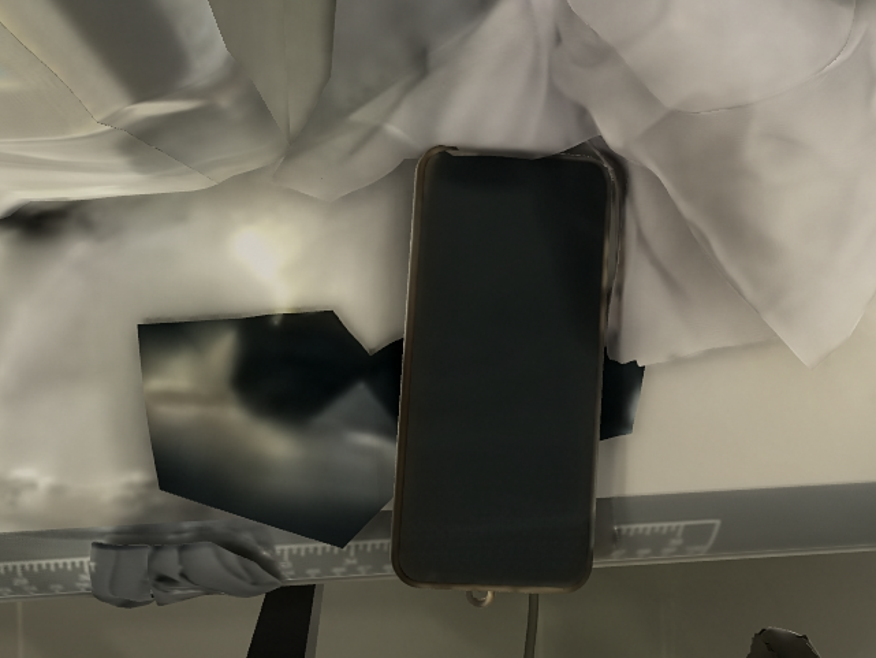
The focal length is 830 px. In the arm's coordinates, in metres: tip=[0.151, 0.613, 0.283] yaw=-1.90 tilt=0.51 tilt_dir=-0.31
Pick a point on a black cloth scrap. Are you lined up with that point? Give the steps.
Black cloth scrap: pixel (306, 379)
Where the gripper would land: (355, 394)
Offset right in the picture ≈ -0.018 m
Offset up in the picture ≈ 0.006 m
Picture right, in the arm's axes = (cos(yaw), sin(yaw)) = (cos(-1.90), sin(-1.90)) = (-0.323, -0.946)
Picture up, in the arm's axes = (-sin(yaw), cos(yaw)) = (0.946, -0.323)
Move = offset right × picture right + offset up × picture up = -0.018 × (-0.323, -0.946) + 0.006 × (0.946, -0.323) = (0.011, 0.015) m
Goal = tip + move = (0.151, 0.613) + (0.011, 0.015) = (0.162, 0.628) m
Length of the move = √(0.011² + 0.015²) = 0.019 m
Lined up (within 0.02 m)? 0.019 < 0.02, so yes
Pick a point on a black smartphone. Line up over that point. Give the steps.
Black smartphone: pixel (477, 279)
Where the gripper would land: (355, 394)
Offset right in the picture ≈ 0.043 m
Offset up in the picture ≈ 0.043 m
Picture right, in the arm's axes = (cos(yaw), sin(yaw)) = (cos(-1.90), sin(-1.90)) = (-0.323, -0.946)
Picture up, in the arm's axes = (-sin(yaw), cos(yaw)) = (0.946, -0.323)
Move = offset right × picture right + offset up × picture up = 0.043 × (-0.323, -0.946) + 0.043 × (0.946, -0.323) = (0.027, -0.055) m
Goal = tip + move = (0.151, 0.613) + (0.027, -0.055) = (0.178, 0.558) m
Length of the move = √(0.027² + (-0.055)²) = 0.061 m
Already lined up (within 0.02 m)? 0.061 ≥ 0.02, so no
